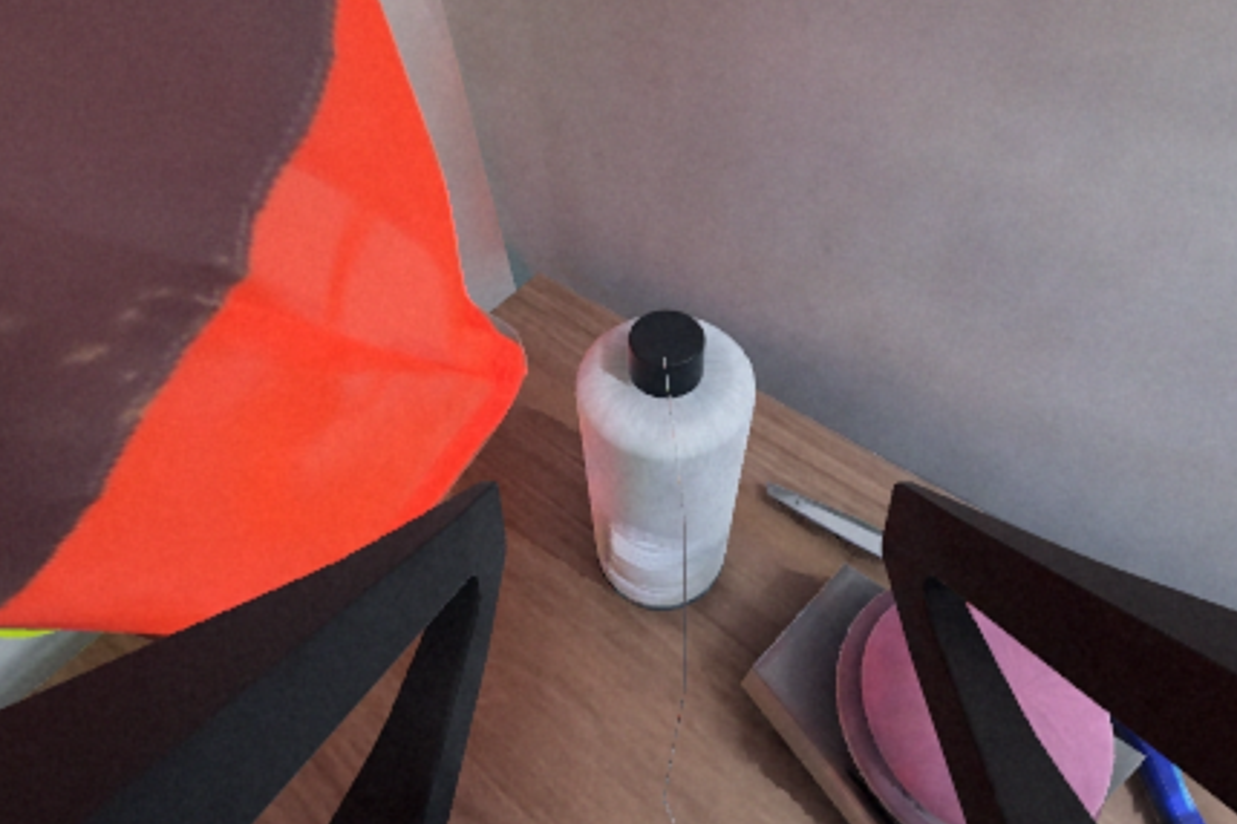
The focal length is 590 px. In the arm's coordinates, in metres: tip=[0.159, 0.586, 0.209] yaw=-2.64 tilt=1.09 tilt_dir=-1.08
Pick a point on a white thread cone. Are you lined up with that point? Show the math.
White thread cone: pixel (655, 520)
Spot straight below the gripper: (670, 674)
Gap right in the picture ≈ -0.006 m
Gap up in the picture ≈ 0.025 m
Picture right, in the arm's axes = (cos(yaw), sin(yaw)) = (cos(-2.64), sin(-2.64)) = (-0.877, -0.481)
Picture up, in the arm's axes = (-sin(yaw), cos(yaw)) = (0.481, -0.877)
Move = gap right · picture right + gap up · picture up = -0.006 · (-0.877, -0.481) + 0.025 · (0.481, -0.877) = (0.017, -0.019) m
New position = tip + move = (0.159, 0.586) + (0.017, -0.019) = (0.176, 0.567) m
Distance to move = √(0.017² + (-0.019)²) = 0.025 m
Lined up (within 0.02 m)? 0.025 ≥ 0.02, so no
